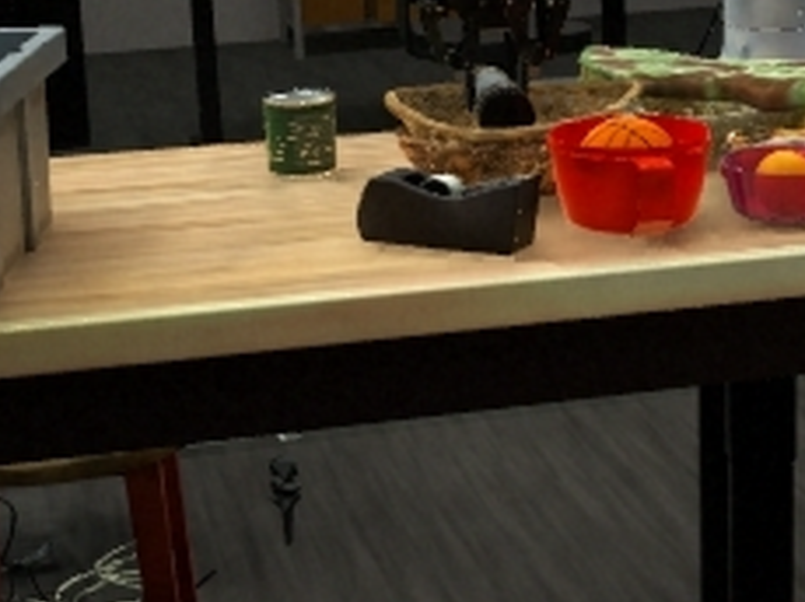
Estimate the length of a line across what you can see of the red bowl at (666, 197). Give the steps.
Real size ≈ 12.7 cm
Edges: (553, 176), (703, 176)
Size in pixels = 703 - 553 = 150 px
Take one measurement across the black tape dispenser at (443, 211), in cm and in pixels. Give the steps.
Real size ≈ 15.6 cm
Edges: (357, 209), (538, 214)
Size in pixels = sqrt((538 - 357)^2 + (214 - 209)^2) = 181 px
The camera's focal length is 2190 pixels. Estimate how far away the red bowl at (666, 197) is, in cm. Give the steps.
Distance from the camera = focal length * real size / size in pixels = 2190 * 12.7 / 150 = 185.4 cm
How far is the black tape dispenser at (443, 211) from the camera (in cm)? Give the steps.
Distance from the camera = focal length * real size / size in pixels = 2190 * 15.6 / 181 = 188.8 cm
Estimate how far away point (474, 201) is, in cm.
179.0
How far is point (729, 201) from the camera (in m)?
1.961
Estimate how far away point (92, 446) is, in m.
1.682
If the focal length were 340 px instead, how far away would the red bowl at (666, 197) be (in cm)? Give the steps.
Distance from the camera = focal length * real size / size in pixels = 340 * 12.7 / 150 = 28.8 cm
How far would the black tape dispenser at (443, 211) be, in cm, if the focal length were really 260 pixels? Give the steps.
Distance from the camera = focal length * real size / size in pixels = 260 * 15.6 / 181 = 22.4 cm
